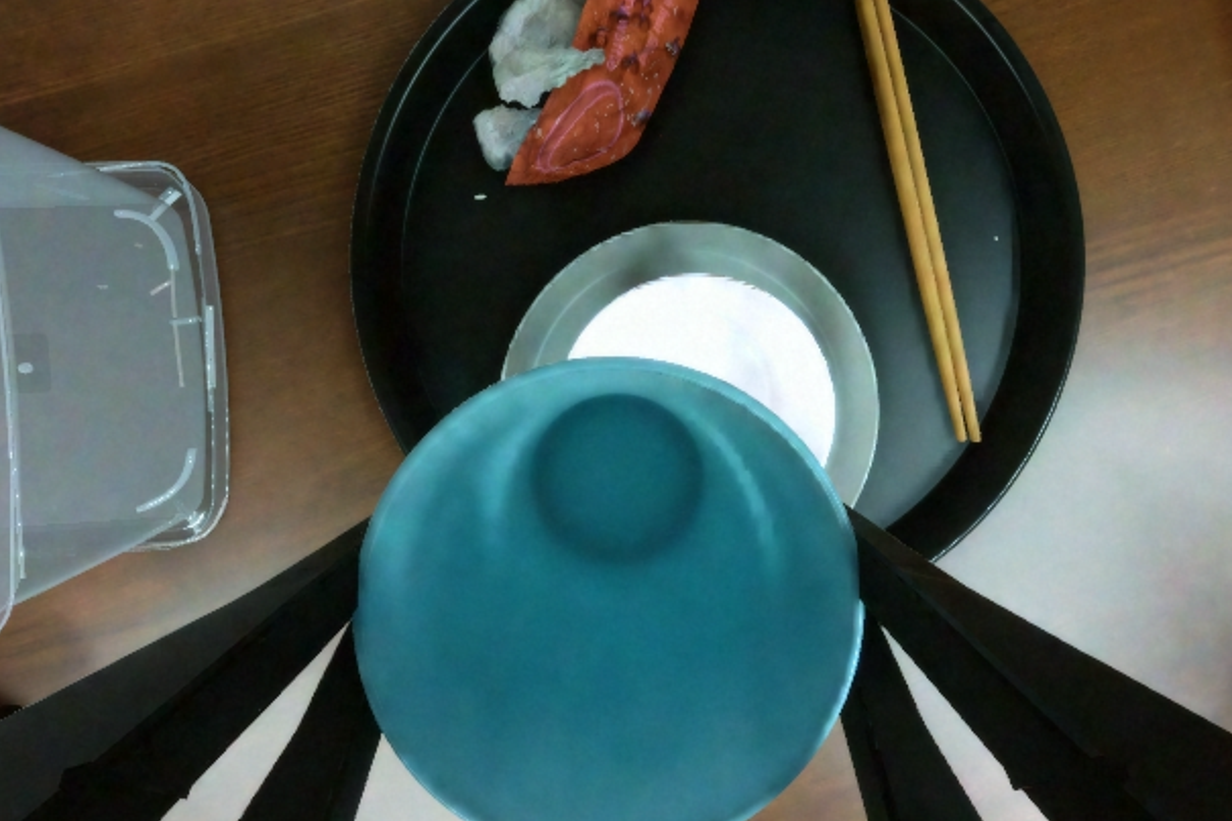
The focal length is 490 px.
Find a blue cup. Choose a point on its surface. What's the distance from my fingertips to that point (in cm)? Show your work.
Where the fingertips would meet: at (616, 526), depth ≈ 9.6 cm
Blue cup: at (605, 565), depth ≈ 15.2 cm
Ahead = object depth - fingertip depth = 15.2 - 9.6 = 5.6 cm
Right of the fingertips ≈ -0.6 cm
Down from the fingertips ≈ 3.1 cm
Total distance = sqrt(ahead^2 + right^2 + down^2) = sqrt(5.6^2 + (-0.6)^2 + 3.1^2) = 6.4 cm
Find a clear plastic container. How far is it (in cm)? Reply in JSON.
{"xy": [212, 485], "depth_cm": 24.1}
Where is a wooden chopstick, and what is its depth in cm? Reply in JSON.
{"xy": [949, 322], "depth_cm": 25.7}
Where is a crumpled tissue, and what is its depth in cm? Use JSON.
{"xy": [530, 35], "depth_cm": 22.7}
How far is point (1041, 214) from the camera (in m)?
0.256
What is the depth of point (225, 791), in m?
0.255
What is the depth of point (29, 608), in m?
0.248
